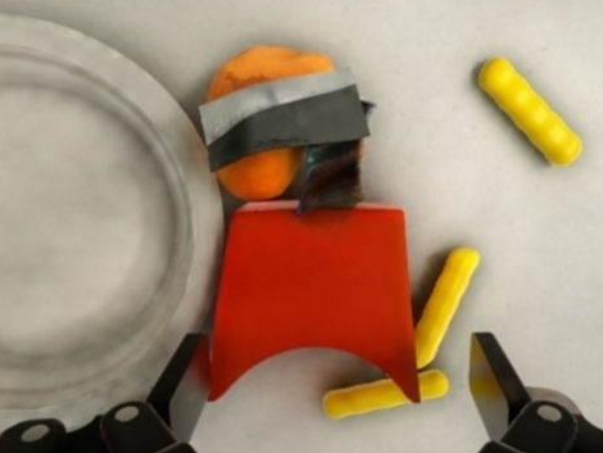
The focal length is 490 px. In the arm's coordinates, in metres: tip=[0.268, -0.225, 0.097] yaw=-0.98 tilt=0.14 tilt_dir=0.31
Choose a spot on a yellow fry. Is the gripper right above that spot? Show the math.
Yellow fry: at (377, 398)
Spot straight below the gripper: (337, 316)
Offset right in the image ≈ 0.016 m
Offset up in the image ≈ -0.032 m
Image right, in the arm's axes = (cos(yaw), sin(yaw)) = (cos(-0.98), sin(-0.98)) = (0.557, -0.830)
Image up, in the arm's axes = (-sin(yaw), cos(yaw)) = (0.830, 0.557)
Move = offset right * image right + offset up * image up = 0.016 * (0.557, -0.830) + (-0.032) * (0.830, 0.557) = (-0.018, -0.031) m
Goal = tip + move = (0.268, -0.225) + (-0.018, -0.031) = (0.250, -0.256) m
Length of the move = sqrt((-0.018)^2 + (-0.031)^2) = 0.036 m
Lined up (within 0.02 m)? 0.036 >= 0.02, so no
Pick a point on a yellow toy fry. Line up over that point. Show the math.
Yellow toy fry: at (468, 259)
Spot straight below the gripper: (337, 316)
Offset right in the image ≈ 0.051 m
Offset up in the image ≈ 0.024 m
Image right, in the arm's axes = (cos(yaw), sin(yaw)) = (cos(-0.98), sin(-0.98)) = (0.557, -0.830)
Image up, in the arm's axes = (-sin(yaw), cos(yaw)) = (0.830, 0.557)
Move = offset right * image right + offset up * image up = 0.051 * (0.557, -0.830) + 0.024 * (0.830, 0.557) = (0.048, -0.029) m
Goal = tip + move = (0.268, -0.225) + (0.048, -0.029) = (0.316, -0.254) m
Length of the move = sqrt(0.048^2 + (-0.029)^2) = 0.056 m
Lined up to begin with (within 0.02 m)? 0.056 >= 0.02, so no
